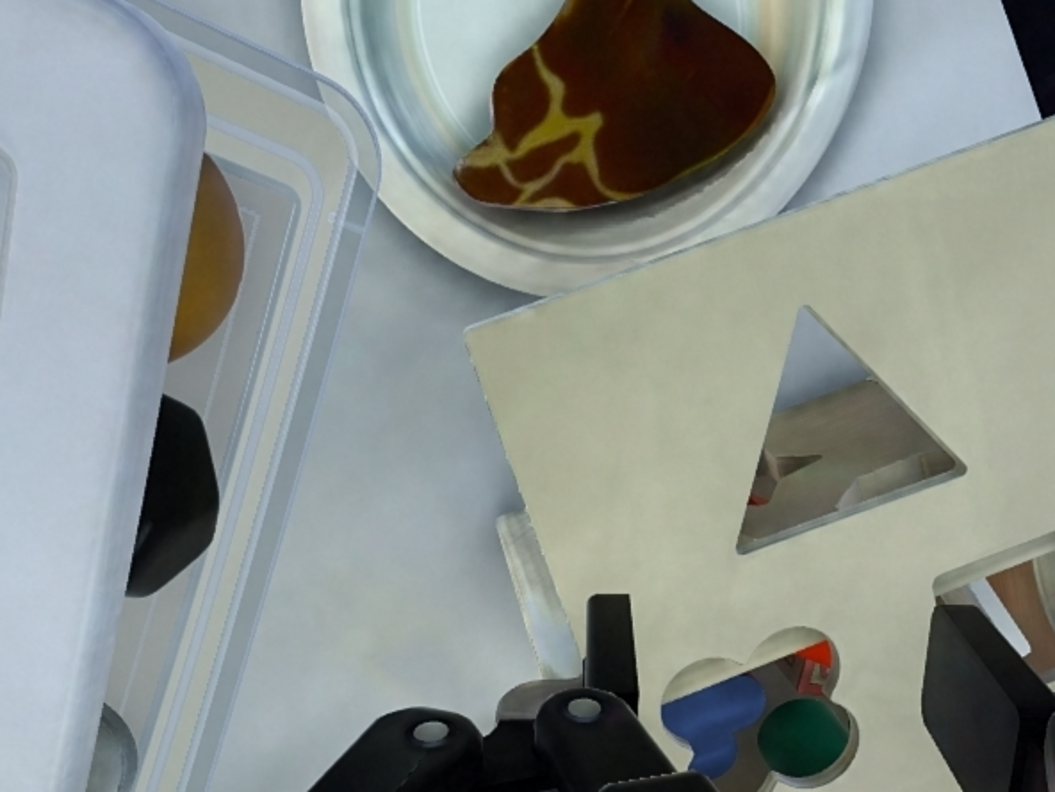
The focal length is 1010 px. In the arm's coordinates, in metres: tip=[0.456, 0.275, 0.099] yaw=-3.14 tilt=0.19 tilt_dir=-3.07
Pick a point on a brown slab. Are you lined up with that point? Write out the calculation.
Brown slab: at (613, 123)
Where the gripper would land: (720, 583)
Error right in the image ≈ 0.000 m
Error up in the image ≈ 0.092 m
Image right, in the arm's axes = (cos(yaw), sin(yaw)) = (cos(-3.14), sin(-3.14)) = (-1.000, -0.002)
Image up, in the arm's axes = (-sin(yaw), cos(yaw)) = (0.002, -1.000)
Move = error right × image right + error up × image up = 0.000 × (-1.000, -0.002) + 0.092 × (0.002, -1.000) = (0.000, -0.092) m
Target = tip + move = (0.456, 0.275) + (0.000, -0.092) = (0.456, 0.183) m
Distance to move = √(0.000² + (-0.092)²) = 0.092 m
Lined up (within 0.02 m)? 0.092 ≥ 0.02, so no
